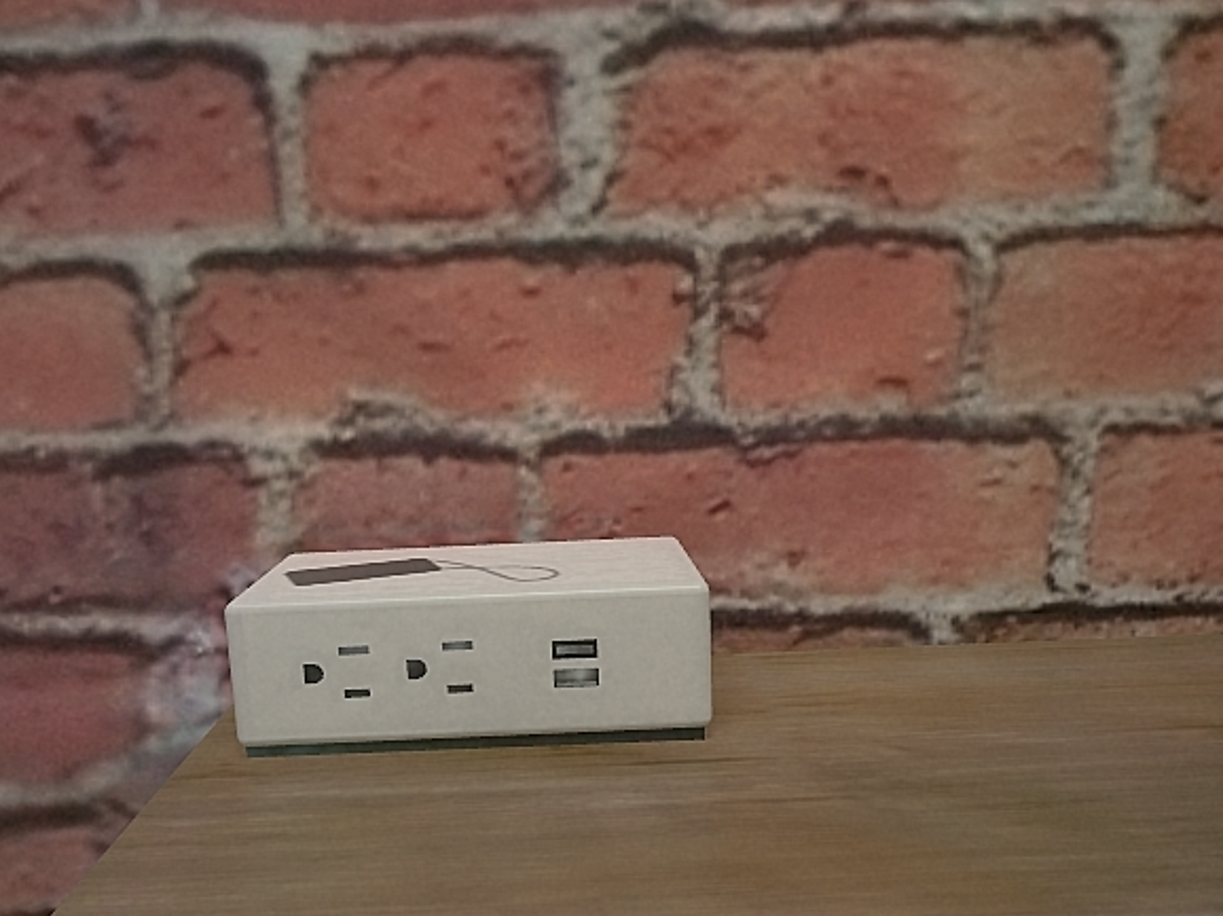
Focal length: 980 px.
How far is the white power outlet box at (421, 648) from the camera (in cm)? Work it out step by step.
Physical size ≈ 13.9 cm
Endpoints: (228, 656), (710, 637)
Size in the image = √((710 - 228)² + (656 - 637)²) = 482 px
Distance from the camera = focal length × physical size / size in the image = 980 × 13.9 / 482 = 28.3 cm
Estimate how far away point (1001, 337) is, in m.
0.357
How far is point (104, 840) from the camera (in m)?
0.399
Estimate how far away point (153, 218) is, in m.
0.355
